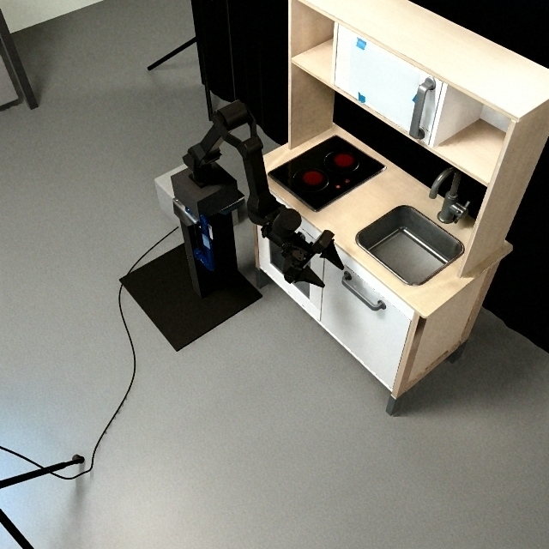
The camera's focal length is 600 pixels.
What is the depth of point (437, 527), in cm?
164.9
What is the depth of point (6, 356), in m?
2.028
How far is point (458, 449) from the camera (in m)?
1.788
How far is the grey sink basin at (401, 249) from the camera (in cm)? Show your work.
Physical size ≈ 22.8 cm
Edge pixels: (378, 218), (442, 270)
Size in the image = √((442 − 378)² + (270 − 218)²) = 82 px
Depth = focal length × physical size ÷ size in the image = 600 × 22.8 ÷ 82 = 166.8 cm
